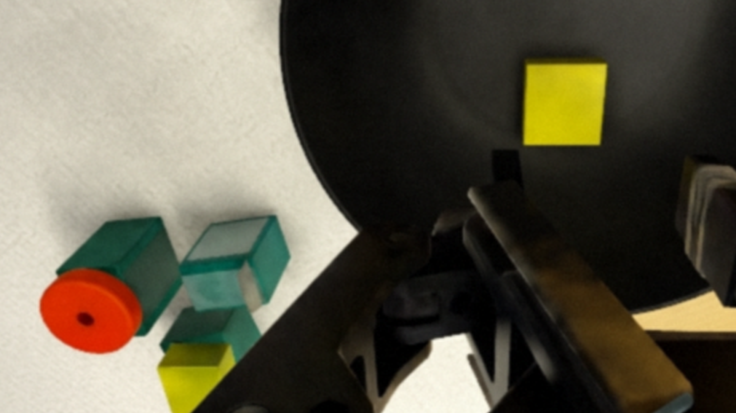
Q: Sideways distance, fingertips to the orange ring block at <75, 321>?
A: 18.4 centimetres to the left
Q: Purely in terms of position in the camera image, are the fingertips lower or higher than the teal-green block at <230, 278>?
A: higher
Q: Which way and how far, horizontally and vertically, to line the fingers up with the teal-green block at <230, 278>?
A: 12.7 centimetres to the left, then 6.7 centimetres down
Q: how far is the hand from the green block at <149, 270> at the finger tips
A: 19.1 centimetres
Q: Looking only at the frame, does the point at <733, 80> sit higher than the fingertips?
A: yes
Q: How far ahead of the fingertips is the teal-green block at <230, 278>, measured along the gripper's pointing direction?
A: 4.8 centimetres
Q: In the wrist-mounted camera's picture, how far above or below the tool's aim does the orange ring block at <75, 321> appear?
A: 7.9 centimetres down
